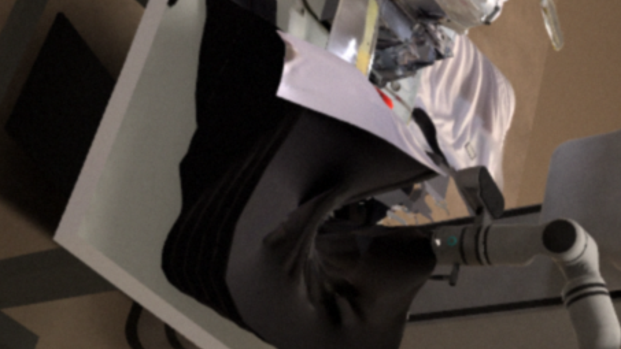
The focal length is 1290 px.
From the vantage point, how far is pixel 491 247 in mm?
1759

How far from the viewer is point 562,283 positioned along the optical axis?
84.44 inches

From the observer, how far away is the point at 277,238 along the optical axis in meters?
1.577

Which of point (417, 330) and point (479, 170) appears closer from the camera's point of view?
point (479, 170)

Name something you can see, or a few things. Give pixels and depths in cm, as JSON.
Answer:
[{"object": "work lamp", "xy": [554, 28], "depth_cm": 189.2}, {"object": "garments", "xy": [359, 319], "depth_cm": 169.3}]

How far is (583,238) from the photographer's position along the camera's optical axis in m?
1.704

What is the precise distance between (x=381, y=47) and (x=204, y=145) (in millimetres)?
438

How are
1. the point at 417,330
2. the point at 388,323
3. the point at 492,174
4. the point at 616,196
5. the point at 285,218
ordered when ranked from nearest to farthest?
1. the point at 285,218
2. the point at 388,323
3. the point at 616,196
4. the point at 417,330
5. the point at 492,174

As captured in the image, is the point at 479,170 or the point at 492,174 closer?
the point at 479,170

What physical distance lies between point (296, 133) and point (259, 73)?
5.28 inches

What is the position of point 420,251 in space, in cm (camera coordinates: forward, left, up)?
(174.2, -14.8, -10.4)

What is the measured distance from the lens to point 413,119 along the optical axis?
2.585 m

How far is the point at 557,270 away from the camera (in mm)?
2169

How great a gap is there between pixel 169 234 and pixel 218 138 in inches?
5.53

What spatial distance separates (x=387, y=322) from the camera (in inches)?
67.59

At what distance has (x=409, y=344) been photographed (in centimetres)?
237.1

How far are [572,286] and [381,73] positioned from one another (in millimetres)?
539

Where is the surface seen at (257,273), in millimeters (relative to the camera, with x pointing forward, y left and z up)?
(1550, 64, -119)
